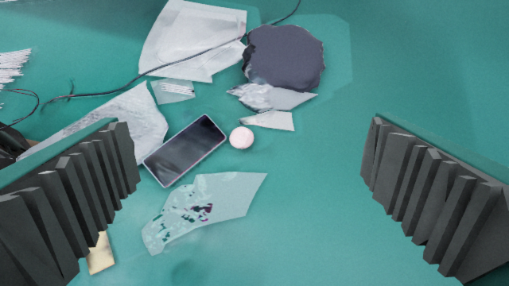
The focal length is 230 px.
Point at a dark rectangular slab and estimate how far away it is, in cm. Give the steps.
Position in the image: (184, 146)
Edges: (152, 175), (216, 123)
Size in pixels = √((216 - 152)² + (175 - 123)²) = 82 px
True size ≈ 16.3 cm
Depth = focal length · true size / size in pixels = 230 · 16.3 / 82 = 45.7 cm
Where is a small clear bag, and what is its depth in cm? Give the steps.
Position in the image: (164, 94)
Edges: (154, 93), (193, 86)
Size in pixels = √((193 - 154)² + (93 - 86)²) = 40 px
True size ≈ 9.1 cm
Depth = focal length · true size / size in pixels = 230 · 9.1 / 40 = 52.3 cm
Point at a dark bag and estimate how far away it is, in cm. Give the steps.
Position in the image: (292, 65)
Edges: (244, 50), (324, 63)
Size in pixels = √((324 - 244)² + (63 - 50)²) = 81 px
True size ≈ 19.8 cm
Depth = focal length · true size / size in pixels = 230 · 19.8 / 81 = 56.2 cm
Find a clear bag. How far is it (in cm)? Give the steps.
Position in the image: (175, 218)
Edges: (141, 229), (266, 175)
Size in pixels = √((266 - 141)² + (229 - 175)²) = 136 px
True size ≈ 25.8 cm
Depth = focal length · true size / size in pixels = 230 · 25.8 / 136 = 43.6 cm
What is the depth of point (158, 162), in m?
0.46
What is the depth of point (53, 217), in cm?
4.5
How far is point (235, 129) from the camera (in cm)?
49.4
